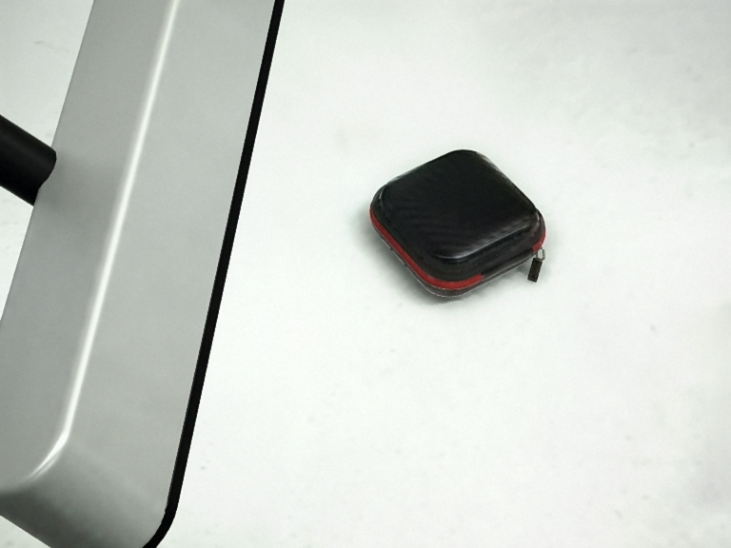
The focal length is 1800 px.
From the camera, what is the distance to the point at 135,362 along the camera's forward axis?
0.384 meters

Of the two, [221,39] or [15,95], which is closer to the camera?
[221,39]

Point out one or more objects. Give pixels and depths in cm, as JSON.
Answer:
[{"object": "small black case", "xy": [464, 236], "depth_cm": 87.2}]

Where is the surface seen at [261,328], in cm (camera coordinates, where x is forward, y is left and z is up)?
(87.0, 5.0, -2.6)

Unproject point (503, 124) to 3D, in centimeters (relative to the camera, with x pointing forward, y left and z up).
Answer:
(97.3, -7.4, 8.1)

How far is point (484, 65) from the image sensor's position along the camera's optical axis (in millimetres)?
1004

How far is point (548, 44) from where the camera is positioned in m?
1.018

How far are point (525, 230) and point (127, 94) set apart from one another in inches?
19.08

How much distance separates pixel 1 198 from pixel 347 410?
8.66 inches

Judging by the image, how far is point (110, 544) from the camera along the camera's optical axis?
1.235ft

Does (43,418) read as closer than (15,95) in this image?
Yes

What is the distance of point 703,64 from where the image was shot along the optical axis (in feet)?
3.324

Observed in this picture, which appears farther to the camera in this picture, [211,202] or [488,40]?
[488,40]

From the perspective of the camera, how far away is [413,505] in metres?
0.806

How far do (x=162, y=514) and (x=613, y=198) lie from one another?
59.2 cm

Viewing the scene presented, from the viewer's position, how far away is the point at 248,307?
0.878 m

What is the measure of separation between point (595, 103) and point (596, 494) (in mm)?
260

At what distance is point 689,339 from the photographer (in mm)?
879
